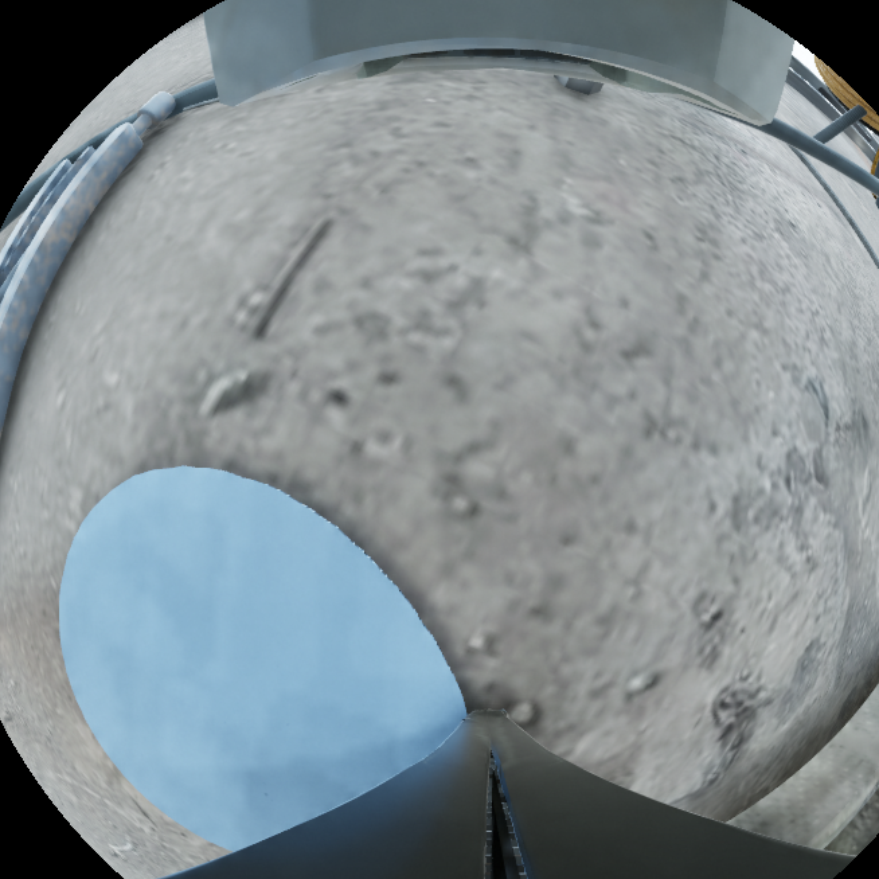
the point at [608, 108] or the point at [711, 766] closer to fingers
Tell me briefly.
Should be the point at [711, 766].
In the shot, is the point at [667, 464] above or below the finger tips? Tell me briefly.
In the shot, the point at [667, 464] is above the finger tips.
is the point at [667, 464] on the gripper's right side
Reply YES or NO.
YES
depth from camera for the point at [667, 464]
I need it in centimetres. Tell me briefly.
Maybe 7.8 centimetres.
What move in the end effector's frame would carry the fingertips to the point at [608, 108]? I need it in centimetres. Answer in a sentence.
The gripper should go 4.9 centimetres to the right, 20.0 centimetres up and 0.8 centimetres forward.
